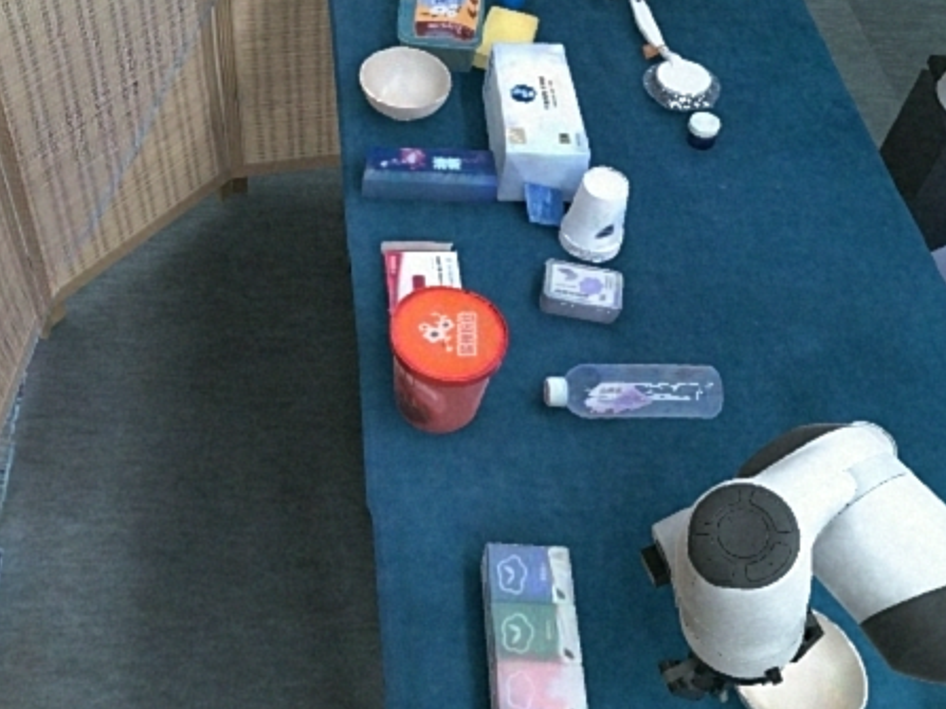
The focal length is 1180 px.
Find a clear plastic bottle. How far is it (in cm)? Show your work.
Pixel: (661, 386)
Opposite edges: (563, 391), (723, 391)
Span in the image = 723 − 563 = 160 px
Real span ≈ 16.6 cm
Distance from the camera = focal length × real span ÷ span in the image = 1180 × 16.6 ÷ 160 = 122.4 cm
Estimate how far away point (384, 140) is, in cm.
154.1
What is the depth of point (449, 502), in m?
1.197
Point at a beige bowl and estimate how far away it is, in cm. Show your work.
Pixel: (398, 85)
Opposite edges: (360, 83), (450, 83)
Span in the image = 450 − 360 = 90 px
Real span ≈ 11.8 cm
Distance from the camera = focal length × real span ÷ span in the image = 1180 × 11.8 ÷ 90 = 154.7 cm
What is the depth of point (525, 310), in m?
1.362
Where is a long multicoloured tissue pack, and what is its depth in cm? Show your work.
Pixel: (517, 646)
Opposite edges: (487, 646), (579, 639)
Span in the image = √((579 − 487)² + (646 − 639)²) = 92 px
Real span ≈ 8.2 cm
Distance from the camera = focal length × real span ÷ span in the image = 1180 × 8.2 ÷ 92 = 105.2 cm
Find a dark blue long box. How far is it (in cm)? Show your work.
Pixel: (381, 183)
Opposite edges: (364, 173), (497, 176)
Span in the image = √((497 − 364)² + (176 − 173)²) = 133 px
Real span ≈ 16.3 cm
Distance from the camera = focal length × real span ÷ span in the image = 1180 × 16.3 ÷ 133 = 144.6 cm
